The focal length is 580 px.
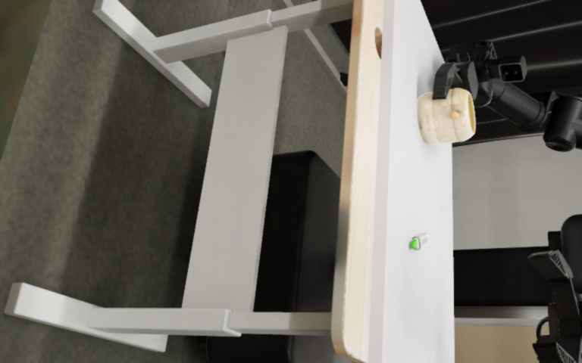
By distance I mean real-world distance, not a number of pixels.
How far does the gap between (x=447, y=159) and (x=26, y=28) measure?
1.306 meters

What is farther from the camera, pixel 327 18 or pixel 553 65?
pixel 553 65

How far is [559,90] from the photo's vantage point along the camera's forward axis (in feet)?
8.047

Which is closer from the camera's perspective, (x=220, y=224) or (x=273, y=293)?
(x=220, y=224)

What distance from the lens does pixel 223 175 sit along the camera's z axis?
1181mm

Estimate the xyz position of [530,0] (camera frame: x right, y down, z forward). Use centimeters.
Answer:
(94.5, -71.5, 228.5)

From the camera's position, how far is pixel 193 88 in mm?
1555

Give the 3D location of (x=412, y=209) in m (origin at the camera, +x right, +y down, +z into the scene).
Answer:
(0.220, 0.050, 1.049)

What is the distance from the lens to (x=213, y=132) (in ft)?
4.077

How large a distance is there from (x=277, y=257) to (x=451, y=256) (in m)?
0.406

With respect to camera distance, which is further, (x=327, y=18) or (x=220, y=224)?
(x=327, y=18)

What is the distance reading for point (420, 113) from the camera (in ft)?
3.741

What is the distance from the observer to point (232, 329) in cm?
101.1

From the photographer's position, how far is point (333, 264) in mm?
1570

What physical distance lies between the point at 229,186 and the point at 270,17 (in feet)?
1.301

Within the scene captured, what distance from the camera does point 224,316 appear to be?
101.6 cm

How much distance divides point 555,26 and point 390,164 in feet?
6.142
